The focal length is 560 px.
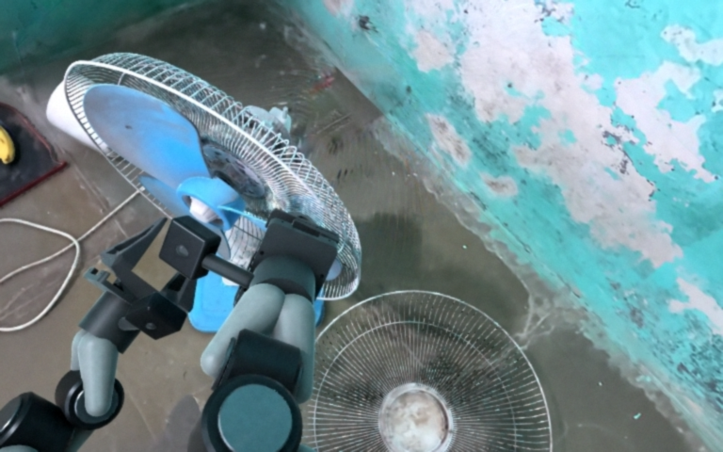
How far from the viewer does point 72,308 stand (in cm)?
92.6

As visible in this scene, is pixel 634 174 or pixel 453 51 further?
pixel 453 51

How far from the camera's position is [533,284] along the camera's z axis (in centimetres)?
107.4

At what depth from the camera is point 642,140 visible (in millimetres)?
775

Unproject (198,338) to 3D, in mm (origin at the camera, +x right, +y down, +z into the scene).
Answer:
(-272, 187, 932)

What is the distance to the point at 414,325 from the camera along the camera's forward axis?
3.279ft

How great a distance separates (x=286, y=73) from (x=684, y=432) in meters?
1.044

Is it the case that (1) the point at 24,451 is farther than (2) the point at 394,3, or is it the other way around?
(2) the point at 394,3

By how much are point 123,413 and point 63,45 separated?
76.6cm

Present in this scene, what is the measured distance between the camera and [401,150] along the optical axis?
1.185 metres

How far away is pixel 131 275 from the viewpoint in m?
0.591

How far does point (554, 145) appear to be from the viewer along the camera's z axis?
2.959ft

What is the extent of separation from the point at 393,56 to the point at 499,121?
26.8cm

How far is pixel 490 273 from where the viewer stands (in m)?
1.073

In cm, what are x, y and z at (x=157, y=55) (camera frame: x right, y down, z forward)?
(-44.2, -37.1, 121.3)

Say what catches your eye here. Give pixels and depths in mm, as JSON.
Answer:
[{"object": "white back wire guard", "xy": [265, 192], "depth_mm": 700}, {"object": "blue fan blade", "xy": [157, 154], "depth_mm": 638}, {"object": "white power cord", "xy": [70, 275], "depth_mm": 939}]

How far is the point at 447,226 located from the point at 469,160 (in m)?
0.136

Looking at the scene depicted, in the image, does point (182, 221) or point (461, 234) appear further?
point (461, 234)
